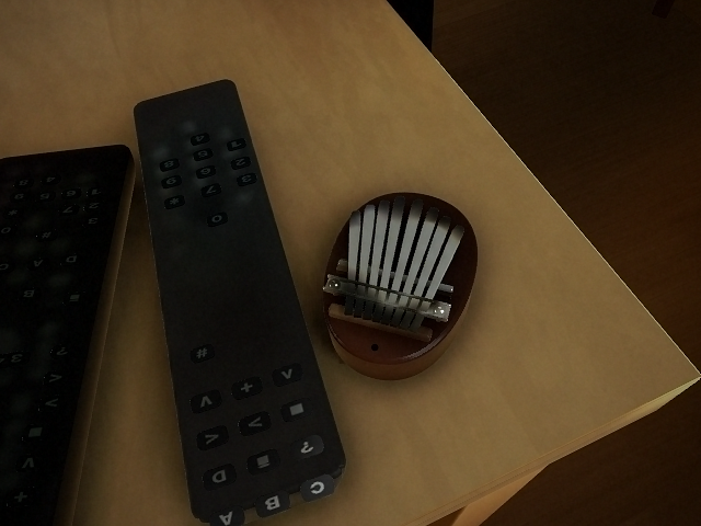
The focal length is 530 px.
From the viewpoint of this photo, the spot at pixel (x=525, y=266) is 19.8 cm away.
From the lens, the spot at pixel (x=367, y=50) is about 27.1 cm away.
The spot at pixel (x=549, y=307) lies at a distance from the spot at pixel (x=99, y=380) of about 16.2 cm.
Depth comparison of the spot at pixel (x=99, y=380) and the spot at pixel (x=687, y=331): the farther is the spot at pixel (x=687, y=331).
